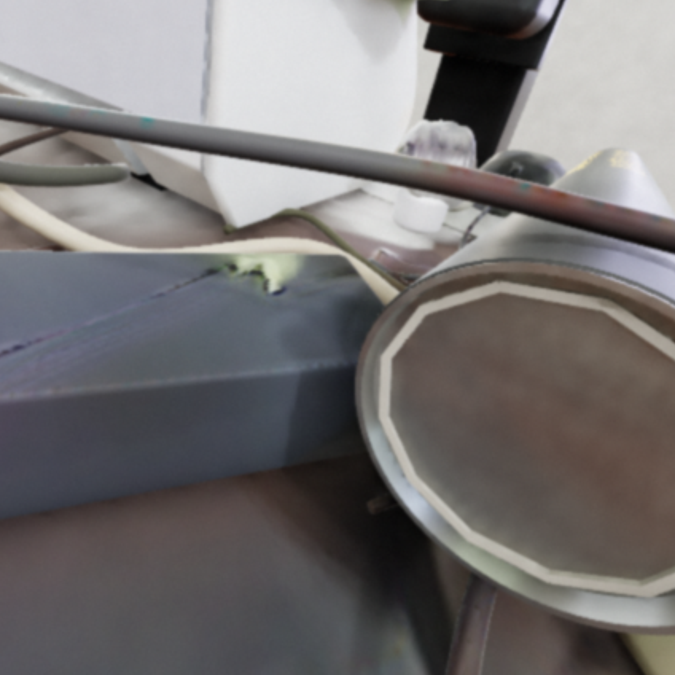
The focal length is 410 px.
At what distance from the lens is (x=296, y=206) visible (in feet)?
0.669

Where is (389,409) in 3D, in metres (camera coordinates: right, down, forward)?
(0.008, 0.010, 0.071)

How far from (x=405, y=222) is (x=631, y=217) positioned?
7.08 inches

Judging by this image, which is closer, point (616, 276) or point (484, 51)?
point (616, 276)

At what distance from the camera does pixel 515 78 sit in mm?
647

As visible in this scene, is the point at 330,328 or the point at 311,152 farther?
the point at 330,328

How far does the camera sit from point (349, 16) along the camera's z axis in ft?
0.527

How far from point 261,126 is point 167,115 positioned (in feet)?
0.120

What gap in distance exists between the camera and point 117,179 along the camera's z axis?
14.7cm

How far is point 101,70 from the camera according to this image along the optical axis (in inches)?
5.89

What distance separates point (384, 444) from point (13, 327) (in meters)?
0.066

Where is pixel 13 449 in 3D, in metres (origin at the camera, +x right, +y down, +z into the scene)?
(-0.051, 0.016, 0.065)

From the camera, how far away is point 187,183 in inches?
6.60

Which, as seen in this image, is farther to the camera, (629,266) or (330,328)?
(330,328)

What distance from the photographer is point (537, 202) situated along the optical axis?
0.050 m

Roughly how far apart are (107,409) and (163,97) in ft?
0.429

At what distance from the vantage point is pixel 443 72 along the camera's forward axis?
0.687 metres
